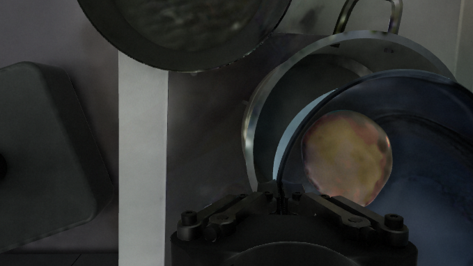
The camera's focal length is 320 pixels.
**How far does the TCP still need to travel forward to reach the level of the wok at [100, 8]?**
about 227 millimeters

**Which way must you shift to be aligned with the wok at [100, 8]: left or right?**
left

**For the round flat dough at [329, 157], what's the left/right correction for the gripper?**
right by 46 millimeters

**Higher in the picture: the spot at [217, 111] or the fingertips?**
the spot at [217, 111]

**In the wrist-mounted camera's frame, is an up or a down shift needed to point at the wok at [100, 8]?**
up

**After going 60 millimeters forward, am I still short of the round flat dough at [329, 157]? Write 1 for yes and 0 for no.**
0

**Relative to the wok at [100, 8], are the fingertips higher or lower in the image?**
lower

